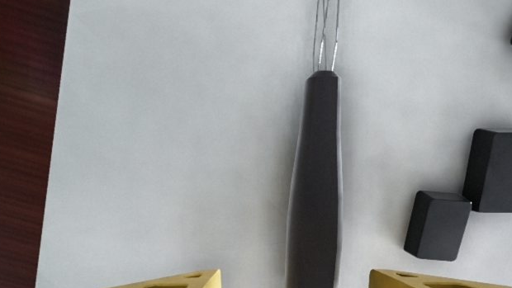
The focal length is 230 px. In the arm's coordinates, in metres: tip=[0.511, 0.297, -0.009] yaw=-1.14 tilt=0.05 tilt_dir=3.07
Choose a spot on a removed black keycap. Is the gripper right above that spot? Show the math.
Removed black keycap: at (501, 192)
Spot straight below the gripper: (291, 254)
Gap right in the image ≈ 0.076 m
Gap up in the image ≈ 0.030 m
Image right, in the arm's axes = (cos(yaw), sin(yaw)) = (cos(-1.14), sin(-1.14)) = (0.418, -0.909)
Image up, in the arm's axes = (-sin(yaw), cos(yaw)) = (0.909, 0.418)
Move = gap right × image right + gap up × image up = 0.076 × (0.418, -0.909) + 0.030 × (0.909, 0.418) = (0.059, -0.057) m
Target = tip + move = (0.511, 0.297) + (0.059, -0.057) = (0.570, 0.240) m
Distance to move = √(0.059² + (-0.057)²) = 0.082 m
Lined up (within 0.02 m)? 0.082 ≥ 0.02, so no
